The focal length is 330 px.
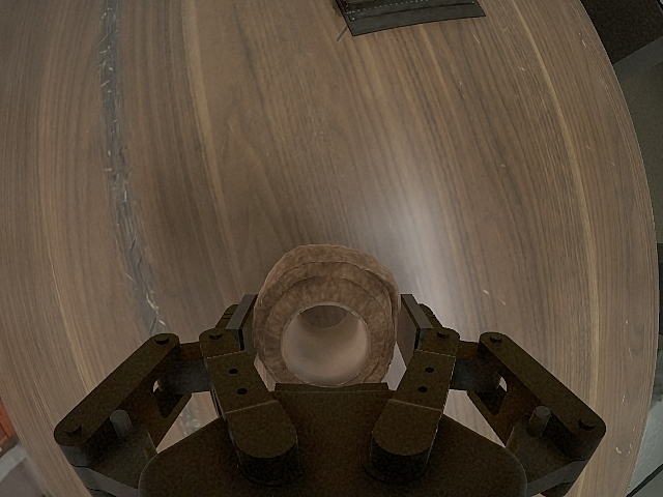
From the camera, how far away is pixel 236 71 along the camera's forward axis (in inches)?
8.34

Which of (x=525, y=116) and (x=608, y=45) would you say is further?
(x=608, y=45)

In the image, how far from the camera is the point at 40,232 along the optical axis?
21.3cm

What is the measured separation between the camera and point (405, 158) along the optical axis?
8.50 inches

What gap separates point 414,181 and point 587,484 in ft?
1.32

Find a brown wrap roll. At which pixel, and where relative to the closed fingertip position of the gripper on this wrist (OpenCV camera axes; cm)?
(306, 276), offset (-0.8, -2.0, -3.0)

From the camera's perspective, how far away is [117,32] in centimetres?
20.8

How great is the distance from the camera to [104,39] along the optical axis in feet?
0.68

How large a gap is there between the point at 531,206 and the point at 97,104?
36.0 cm

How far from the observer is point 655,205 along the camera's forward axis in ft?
3.62

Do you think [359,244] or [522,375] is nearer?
[522,375]

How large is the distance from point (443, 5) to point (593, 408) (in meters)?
0.39

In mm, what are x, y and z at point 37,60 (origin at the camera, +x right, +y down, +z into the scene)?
(-306, -196, 206)

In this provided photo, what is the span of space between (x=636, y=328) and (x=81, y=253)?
515mm

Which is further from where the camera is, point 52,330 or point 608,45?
point 608,45

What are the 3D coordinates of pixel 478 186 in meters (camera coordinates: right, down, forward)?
(0.105, -0.044, 0.217)

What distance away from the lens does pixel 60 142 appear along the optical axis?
0.691 ft

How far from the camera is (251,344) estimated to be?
12.6cm
